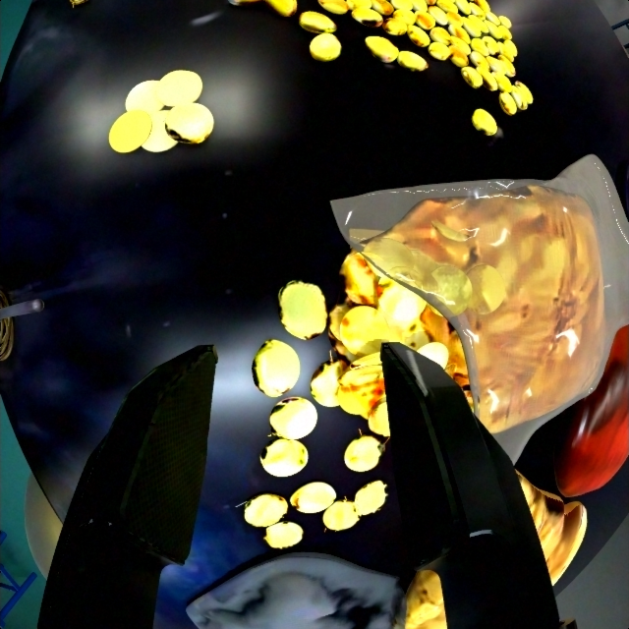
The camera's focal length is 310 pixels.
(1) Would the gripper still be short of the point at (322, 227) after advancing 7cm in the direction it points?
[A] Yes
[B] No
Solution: [A]
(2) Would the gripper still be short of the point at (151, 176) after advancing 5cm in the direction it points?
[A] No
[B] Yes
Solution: [B]
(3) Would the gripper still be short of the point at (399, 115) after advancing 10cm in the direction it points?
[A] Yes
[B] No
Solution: [A]
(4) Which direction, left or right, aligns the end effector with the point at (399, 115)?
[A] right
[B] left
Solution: [A]
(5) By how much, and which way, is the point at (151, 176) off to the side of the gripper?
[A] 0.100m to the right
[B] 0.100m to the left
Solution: [B]
